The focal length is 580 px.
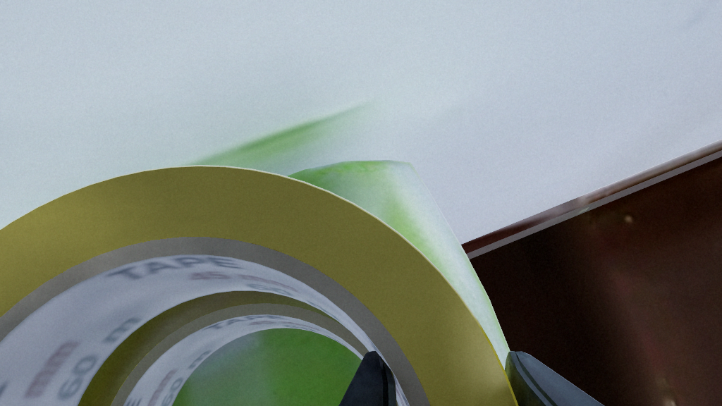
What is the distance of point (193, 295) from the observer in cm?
13.3

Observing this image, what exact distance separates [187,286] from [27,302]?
0.111ft

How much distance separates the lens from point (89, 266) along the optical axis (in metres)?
0.10

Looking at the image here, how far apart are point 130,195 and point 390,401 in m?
0.06

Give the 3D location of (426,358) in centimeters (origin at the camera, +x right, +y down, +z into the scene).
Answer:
(1.0, 2.4, 9.1)

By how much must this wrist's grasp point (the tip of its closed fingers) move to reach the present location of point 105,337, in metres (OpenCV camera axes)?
(-0.069, -0.004, 0.020)

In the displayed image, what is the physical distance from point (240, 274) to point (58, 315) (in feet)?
0.10

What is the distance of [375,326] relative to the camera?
9.2cm

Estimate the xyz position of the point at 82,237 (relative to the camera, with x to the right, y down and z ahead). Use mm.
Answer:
(-47, 6, 97)

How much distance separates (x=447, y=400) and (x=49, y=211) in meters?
0.07

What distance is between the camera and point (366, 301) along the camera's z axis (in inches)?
3.68

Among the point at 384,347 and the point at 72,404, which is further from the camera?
the point at 72,404

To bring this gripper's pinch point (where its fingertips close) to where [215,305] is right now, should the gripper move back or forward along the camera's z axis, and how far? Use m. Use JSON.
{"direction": "forward", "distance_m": 0.052}

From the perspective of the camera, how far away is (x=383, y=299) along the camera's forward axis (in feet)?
0.31

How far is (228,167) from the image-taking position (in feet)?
0.33

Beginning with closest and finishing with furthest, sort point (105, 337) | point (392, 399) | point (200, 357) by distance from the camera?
point (392, 399) → point (105, 337) → point (200, 357)

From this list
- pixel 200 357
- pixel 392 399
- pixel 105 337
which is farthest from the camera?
pixel 200 357

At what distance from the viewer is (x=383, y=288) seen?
9.4cm

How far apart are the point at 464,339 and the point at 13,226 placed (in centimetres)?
7.7

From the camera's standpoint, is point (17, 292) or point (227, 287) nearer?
point (17, 292)

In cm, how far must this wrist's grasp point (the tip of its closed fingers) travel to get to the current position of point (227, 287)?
5.4

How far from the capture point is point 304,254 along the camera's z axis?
0.10 m

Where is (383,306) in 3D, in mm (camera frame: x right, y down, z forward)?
(4, 17, 93)

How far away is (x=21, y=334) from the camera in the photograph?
0.10 m

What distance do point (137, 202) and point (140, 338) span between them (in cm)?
6.9

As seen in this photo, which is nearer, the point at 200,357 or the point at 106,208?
the point at 106,208
